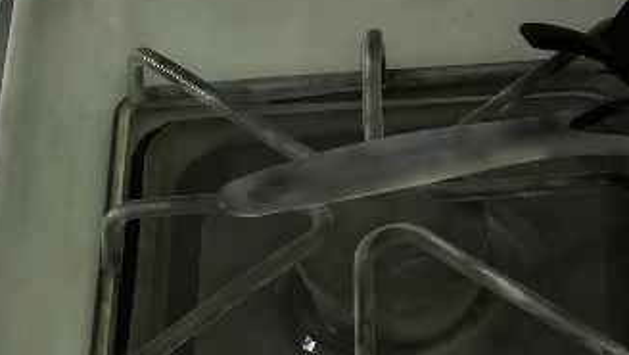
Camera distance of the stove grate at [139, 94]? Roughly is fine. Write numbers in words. Four feet.
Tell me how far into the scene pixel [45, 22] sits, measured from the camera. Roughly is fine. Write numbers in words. Five feet.
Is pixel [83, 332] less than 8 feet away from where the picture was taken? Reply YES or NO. YES.
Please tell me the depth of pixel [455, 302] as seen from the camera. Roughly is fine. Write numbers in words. Four feet.
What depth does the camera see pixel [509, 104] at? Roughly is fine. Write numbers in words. Four feet.
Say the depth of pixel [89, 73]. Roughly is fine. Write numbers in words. Five feet.
